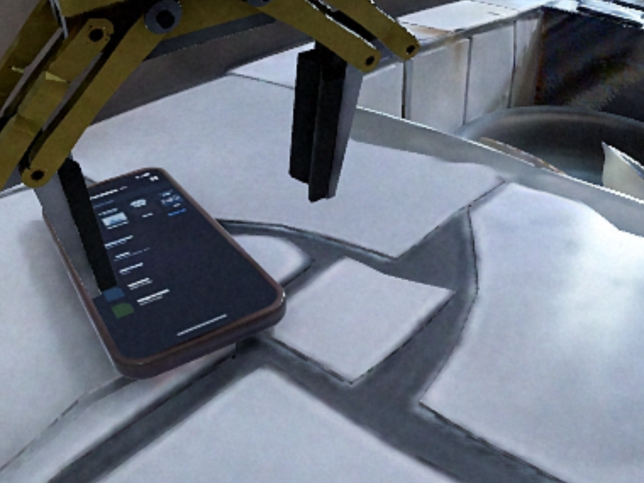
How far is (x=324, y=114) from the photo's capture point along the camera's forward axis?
22.7 centimetres

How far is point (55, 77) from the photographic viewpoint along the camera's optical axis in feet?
0.48

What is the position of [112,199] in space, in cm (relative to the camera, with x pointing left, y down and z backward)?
(12.6, -2.6, -35.4)

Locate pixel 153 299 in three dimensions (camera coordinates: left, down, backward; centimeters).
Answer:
(7.8, 2.6, -27.4)

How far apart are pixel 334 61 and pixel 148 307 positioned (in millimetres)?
137

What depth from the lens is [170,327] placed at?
25.7cm

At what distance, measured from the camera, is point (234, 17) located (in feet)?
0.56

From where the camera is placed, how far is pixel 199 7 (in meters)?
0.16

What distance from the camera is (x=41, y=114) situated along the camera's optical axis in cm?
15.0

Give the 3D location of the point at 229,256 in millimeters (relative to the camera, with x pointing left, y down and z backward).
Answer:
(46, 7, -301)

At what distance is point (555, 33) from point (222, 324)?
0.85 m

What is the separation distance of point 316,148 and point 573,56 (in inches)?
31.87

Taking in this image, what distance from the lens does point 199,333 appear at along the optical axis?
0.835ft

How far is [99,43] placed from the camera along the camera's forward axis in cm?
14.5

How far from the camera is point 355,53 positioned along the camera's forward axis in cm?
20.2
